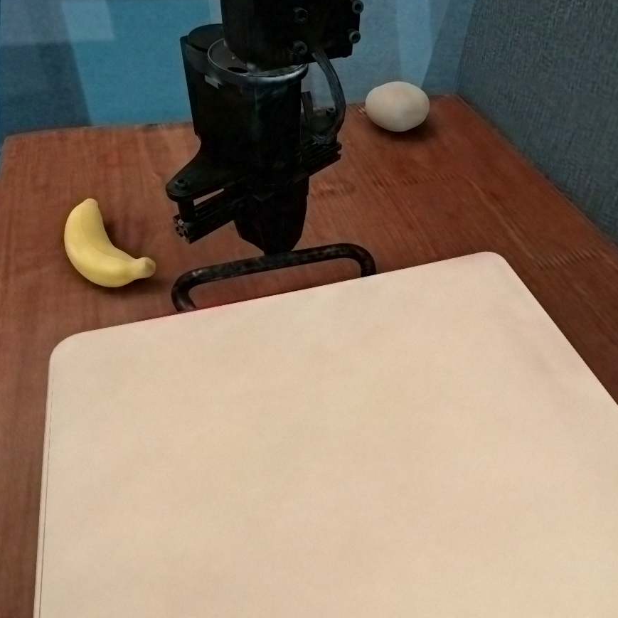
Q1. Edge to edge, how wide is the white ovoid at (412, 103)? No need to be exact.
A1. approximately 0.06 m

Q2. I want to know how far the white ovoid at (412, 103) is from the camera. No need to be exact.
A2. approximately 0.41 m

